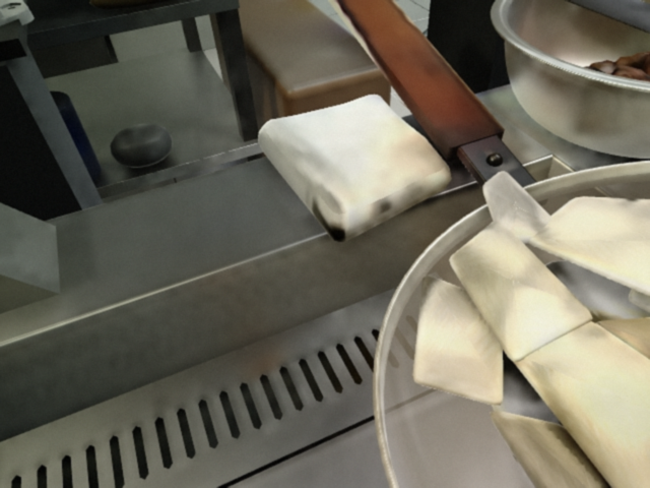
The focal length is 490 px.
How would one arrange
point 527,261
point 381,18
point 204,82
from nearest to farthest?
point 527,261, point 381,18, point 204,82

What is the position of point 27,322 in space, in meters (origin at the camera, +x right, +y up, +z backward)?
(-0.135, -0.036, -0.223)

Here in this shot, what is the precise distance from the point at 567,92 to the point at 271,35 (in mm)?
1198

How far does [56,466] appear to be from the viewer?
0.791ft

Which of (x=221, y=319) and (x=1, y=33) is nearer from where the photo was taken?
(x=221, y=319)

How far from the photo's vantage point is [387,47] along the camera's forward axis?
0.330 meters

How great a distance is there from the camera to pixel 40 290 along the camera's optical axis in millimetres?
228

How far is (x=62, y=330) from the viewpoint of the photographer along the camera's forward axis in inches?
8.75

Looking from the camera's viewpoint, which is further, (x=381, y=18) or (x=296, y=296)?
(x=381, y=18)

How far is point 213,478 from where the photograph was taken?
0.233 m

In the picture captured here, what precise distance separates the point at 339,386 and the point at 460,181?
0.134 m

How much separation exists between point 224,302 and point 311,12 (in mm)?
1361

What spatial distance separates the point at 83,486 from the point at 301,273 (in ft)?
0.477

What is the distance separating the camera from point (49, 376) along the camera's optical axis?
236 mm

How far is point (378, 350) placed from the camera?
18.0 cm

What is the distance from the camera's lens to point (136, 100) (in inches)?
54.19

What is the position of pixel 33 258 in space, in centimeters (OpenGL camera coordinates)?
(-14.2, -0.7, -23.8)

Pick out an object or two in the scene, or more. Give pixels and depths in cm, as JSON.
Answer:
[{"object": "white folded towel", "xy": [353, 193], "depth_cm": 24.3}]
